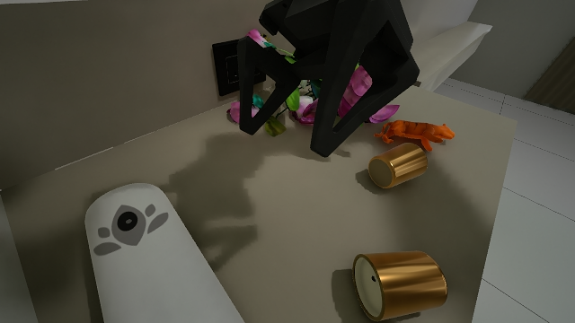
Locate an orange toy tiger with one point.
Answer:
[424,135]

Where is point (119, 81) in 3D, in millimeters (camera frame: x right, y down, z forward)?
(-231, -110, 309)

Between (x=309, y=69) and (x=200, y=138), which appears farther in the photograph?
(x=200, y=138)

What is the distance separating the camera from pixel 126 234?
0.185 m

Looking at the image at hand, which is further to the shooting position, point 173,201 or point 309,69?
point 173,201

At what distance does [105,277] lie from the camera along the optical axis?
165 millimetres

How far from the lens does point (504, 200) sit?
1.412 metres

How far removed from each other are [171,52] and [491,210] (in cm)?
51.1

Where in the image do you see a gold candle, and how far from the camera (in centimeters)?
(406,280), 18.2 centimeters

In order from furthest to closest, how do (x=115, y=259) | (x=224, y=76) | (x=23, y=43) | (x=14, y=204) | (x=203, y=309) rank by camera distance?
(x=224, y=76), (x=14, y=204), (x=23, y=43), (x=115, y=259), (x=203, y=309)

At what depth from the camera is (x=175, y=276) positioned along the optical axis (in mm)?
162

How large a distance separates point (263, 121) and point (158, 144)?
23.5cm

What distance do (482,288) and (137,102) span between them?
1.444 metres

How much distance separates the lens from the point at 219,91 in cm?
43.2

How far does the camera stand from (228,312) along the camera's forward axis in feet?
0.521

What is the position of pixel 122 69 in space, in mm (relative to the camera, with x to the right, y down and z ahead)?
(-224, -125, 305)

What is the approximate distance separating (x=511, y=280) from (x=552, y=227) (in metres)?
0.562

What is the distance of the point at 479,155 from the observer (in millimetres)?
397

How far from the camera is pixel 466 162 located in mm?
379
